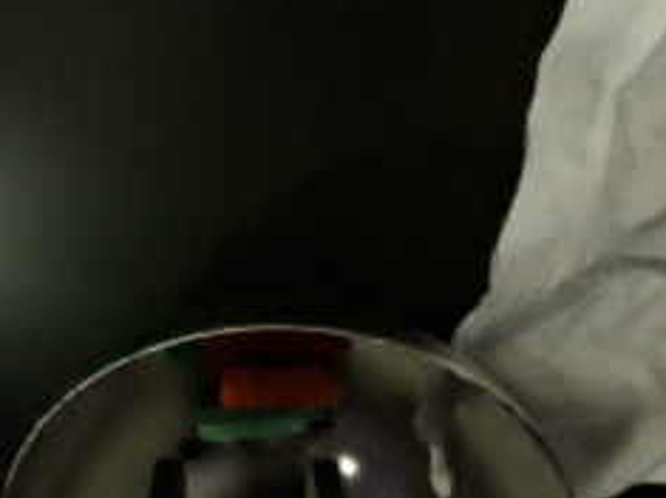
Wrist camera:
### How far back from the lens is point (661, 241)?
I'd estimate 167 mm.

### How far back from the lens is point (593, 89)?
I'd estimate 148 mm.

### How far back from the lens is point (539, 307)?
I'd estimate 161 mm.

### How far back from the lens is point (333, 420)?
I'd estimate 192 mm.

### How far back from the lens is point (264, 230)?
I'd estimate 173 mm.

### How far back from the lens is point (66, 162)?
I'd estimate 164 mm.

